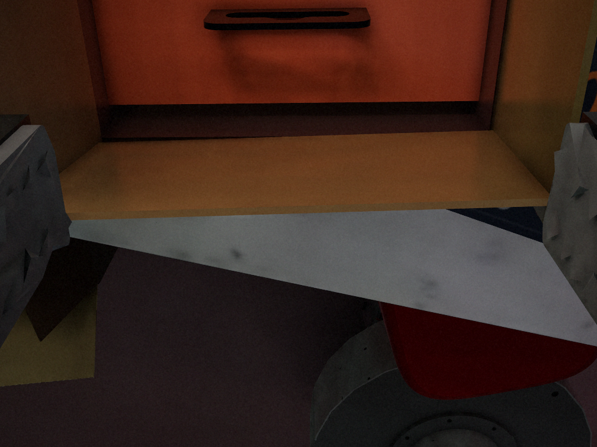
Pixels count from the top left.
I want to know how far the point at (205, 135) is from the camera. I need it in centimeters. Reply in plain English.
The camera is 17.7 centimeters from the point at (205, 135).
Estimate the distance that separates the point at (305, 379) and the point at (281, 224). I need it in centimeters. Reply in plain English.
I'd say 122.7 centimeters.
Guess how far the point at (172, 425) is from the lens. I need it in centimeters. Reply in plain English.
It's roughly 165.9 centimeters from the lens.
